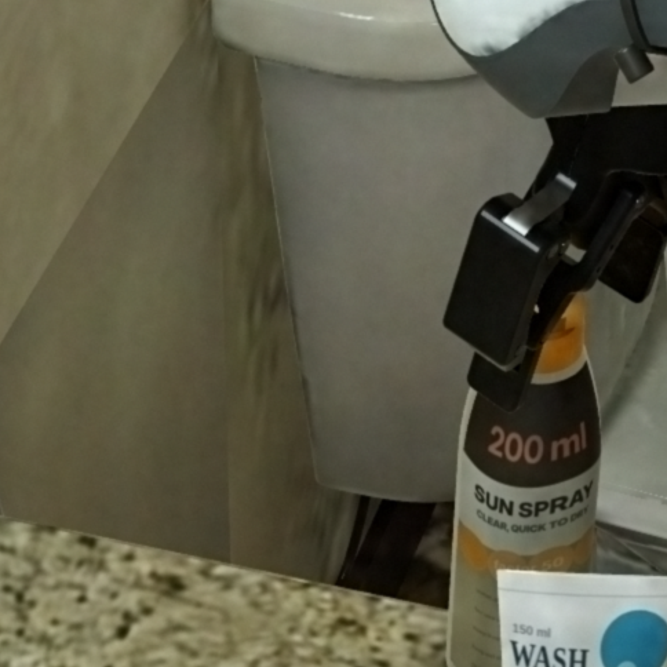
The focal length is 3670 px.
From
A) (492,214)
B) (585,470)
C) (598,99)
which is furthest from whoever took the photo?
(585,470)

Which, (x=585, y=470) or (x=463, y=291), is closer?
(x=463, y=291)

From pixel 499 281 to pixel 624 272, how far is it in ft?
0.43

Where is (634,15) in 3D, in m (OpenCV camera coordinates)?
(0.079, -0.084, 0.966)

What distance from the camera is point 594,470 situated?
1365 millimetres

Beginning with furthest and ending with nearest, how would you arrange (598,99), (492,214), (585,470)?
1. (585,470)
2. (492,214)
3. (598,99)

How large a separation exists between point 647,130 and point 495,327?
87mm

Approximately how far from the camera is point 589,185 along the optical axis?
122.2 centimetres

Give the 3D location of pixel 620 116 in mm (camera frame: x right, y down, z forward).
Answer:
(94, -71, 1199)

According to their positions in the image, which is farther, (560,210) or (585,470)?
(585,470)

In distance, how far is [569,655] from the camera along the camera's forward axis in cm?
122.5

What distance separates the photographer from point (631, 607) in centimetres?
121.4

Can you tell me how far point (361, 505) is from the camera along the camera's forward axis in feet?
8.03

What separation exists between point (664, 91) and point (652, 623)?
0.24 meters

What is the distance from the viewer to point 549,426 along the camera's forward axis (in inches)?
52.69

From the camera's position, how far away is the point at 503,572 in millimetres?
1210

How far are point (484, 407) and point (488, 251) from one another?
0.457 feet

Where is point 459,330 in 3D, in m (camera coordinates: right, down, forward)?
(0.043, -0.001, 1.245)

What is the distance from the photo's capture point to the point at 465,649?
1422 mm

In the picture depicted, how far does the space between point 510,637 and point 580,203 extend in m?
0.15

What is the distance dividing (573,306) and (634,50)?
14.12 inches

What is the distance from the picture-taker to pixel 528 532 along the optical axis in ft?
4.49
